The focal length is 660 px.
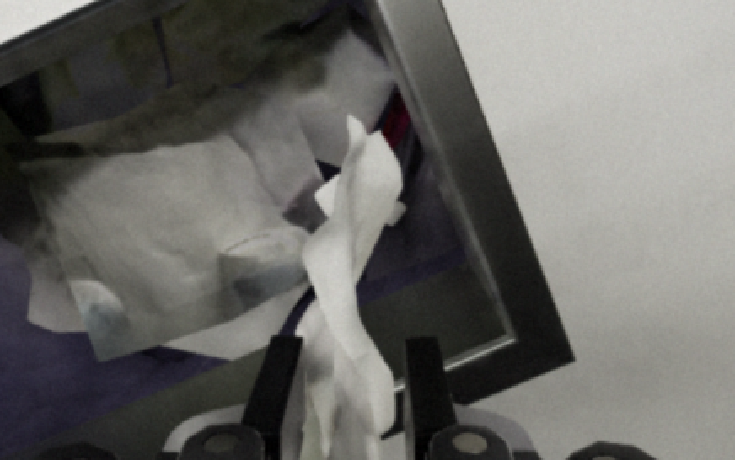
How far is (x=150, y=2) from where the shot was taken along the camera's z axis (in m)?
0.227

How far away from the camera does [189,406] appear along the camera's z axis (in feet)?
0.934

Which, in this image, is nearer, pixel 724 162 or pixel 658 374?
pixel 724 162

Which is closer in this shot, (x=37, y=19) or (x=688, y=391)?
(x=37, y=19)

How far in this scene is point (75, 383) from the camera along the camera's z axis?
0.517m

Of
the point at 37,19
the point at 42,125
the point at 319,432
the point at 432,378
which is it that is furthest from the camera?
the point at 42,125

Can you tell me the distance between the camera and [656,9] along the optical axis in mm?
201

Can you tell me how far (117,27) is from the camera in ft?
0.820

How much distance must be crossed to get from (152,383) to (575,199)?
441mm

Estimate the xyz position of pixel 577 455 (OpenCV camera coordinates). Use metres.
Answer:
(0.029, 0.032, 0.093)

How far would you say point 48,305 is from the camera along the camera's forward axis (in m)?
0.469

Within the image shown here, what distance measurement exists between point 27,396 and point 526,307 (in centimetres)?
39.3

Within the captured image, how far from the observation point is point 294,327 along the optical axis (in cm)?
53.7

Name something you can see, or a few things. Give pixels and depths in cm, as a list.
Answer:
- white tissue (363,199): 12.3 cm

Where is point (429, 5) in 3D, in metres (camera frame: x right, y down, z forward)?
(0.018, -0.067, 0.196)

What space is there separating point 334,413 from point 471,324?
125 mm

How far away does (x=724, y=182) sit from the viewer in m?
0.218

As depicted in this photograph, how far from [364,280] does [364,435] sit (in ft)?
1.473
